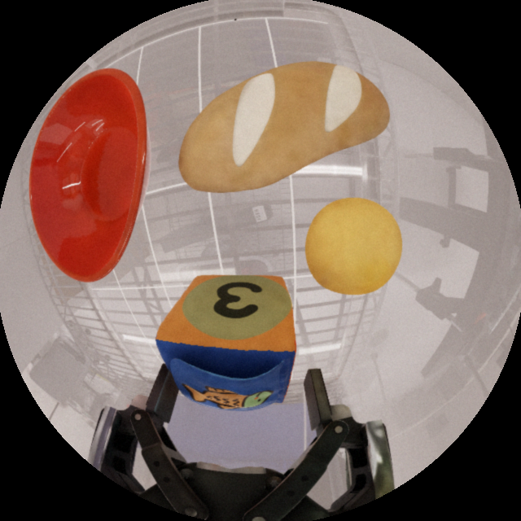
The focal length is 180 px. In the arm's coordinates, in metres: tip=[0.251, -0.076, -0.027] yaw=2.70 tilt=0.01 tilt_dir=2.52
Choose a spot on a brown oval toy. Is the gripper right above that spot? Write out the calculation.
Brown oval toy: at (311, 111)
Spot straight below the gripper: (245, 313)
Error right in the picture: about 0.036 m
Error up in the picture: about 0.148 m
Picture right, in the arm's axes = (cos(yaw), sin(yaw)) = (cos(2.70), sin(2.70)) = (-0.904, 0.427)
Picture up, in the arm's axes = (-sin(yaw), cos(yaw)) = (-0.427, -0.904)
Move = error right * picture right + error up * picture up = 0.036 * (-0.904, 0.427) + 0.148 * (-0.427, -0.904) = (-0.096, -0.118) m
Target = tip + move = (0.251, -0.076) + (-0.096, -0.118) = (0.155, -0.194) m
Distance to move = sqrt((-0.096)^2 + (-0.118)^2) = 0.152 m
Lined up (within 0.02 m)? 0.152 >= 0.02, so no
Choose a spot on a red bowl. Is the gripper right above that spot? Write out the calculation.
Red bowl: at (96, 190)
Spot straight below the gripper: (245, 313)
Error right in the picture: about -0.140 m
Error up in the picture: about 0.126 m
Picture right, in the arm's axes = (cos(yaw), sin(yaw)) = (cos(2.70), sin(2.70)) = (-0.904, 0.427)
Picture up, in the arm's axes = (-sin(yaw), cos(yaw)) = (-0.427, -0.904)
Move = error right * picture right + error up * picture up = -0.140 * (-0.904, 0.427) + 0.126 * (-0.427, -0.904) = (0.073, -0.174) m
Target = tip + move = (0.251, -0.076) + (0.073, -0.174) = (0.324, -0.250) m
Distance to move = sqrt(0.073^2 + (-0.174)^2) = 0.189 m
Lined up (within 0.02 m)? 0.189 >= 0.02, so no
